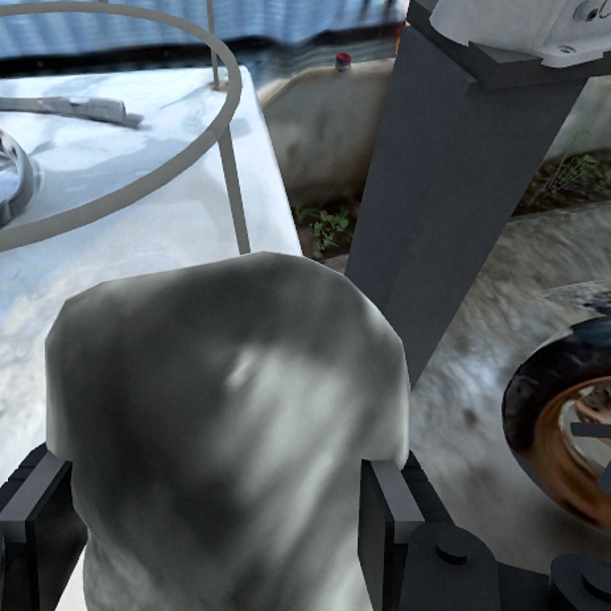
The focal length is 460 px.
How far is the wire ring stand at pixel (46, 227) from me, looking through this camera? About 0.097 meters
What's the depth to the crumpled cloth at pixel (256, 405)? About 0.091 meters
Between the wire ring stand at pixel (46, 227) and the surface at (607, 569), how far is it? About 0.116 meters
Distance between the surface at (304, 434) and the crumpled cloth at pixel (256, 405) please About 0.012 meters
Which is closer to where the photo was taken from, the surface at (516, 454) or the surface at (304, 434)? The surface at (304, 434)
